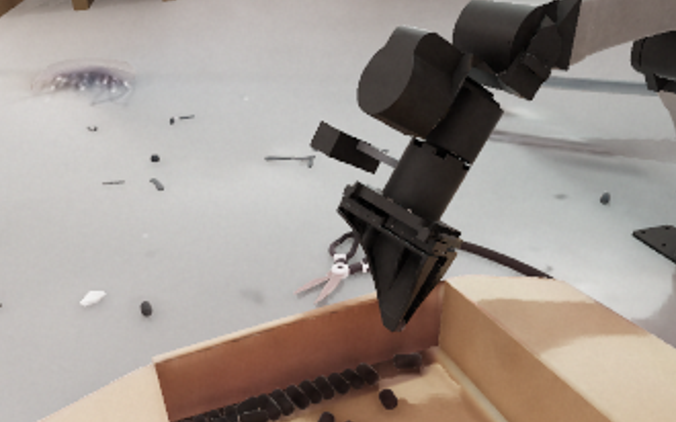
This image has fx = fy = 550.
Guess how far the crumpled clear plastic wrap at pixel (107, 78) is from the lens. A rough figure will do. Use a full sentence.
The crumpled clear plastic wrap at pixel (107, 78) sits 1.79 metres from the camera.
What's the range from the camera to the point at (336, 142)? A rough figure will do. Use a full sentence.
The estimated depth of the point at (336, 142) from the camera is 0.51 metres.
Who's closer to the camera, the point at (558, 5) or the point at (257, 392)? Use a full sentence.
Comparing the point at (558, 5) and the point at (257, 392), the smaller distance from the camera belongs to the point at (558, 5).
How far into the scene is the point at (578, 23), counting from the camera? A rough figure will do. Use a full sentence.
The z-distance from the camera to the point at (578, 23) is 0.48 metres.
